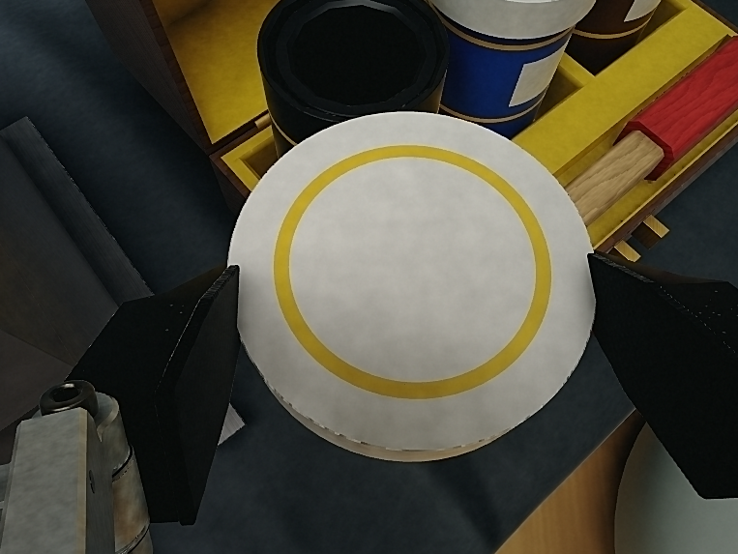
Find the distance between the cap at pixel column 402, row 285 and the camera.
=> 11.4 cm
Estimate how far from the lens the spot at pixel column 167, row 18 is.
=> 29.8 cm
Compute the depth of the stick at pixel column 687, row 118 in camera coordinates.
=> 26.3 cm
